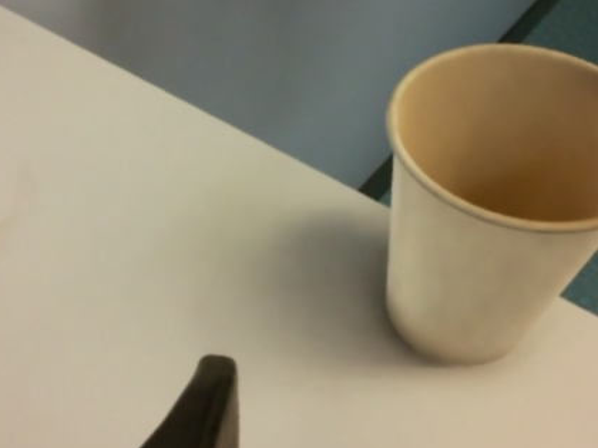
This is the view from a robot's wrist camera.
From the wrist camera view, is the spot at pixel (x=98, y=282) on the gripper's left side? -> yes
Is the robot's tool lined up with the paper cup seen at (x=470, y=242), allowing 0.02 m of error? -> yes
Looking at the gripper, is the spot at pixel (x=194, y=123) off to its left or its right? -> Should be left.
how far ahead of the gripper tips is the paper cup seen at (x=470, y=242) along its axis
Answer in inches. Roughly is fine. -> Roughly 3 in ahead of the tips.
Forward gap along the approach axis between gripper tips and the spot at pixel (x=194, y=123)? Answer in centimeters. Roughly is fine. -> Estimated 22 cm.
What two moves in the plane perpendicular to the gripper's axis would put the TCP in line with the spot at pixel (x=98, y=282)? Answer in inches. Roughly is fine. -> Move the gripper 4 in to the left and 2 in down.
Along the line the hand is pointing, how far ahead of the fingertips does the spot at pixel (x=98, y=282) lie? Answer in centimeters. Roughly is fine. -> 14 cm.
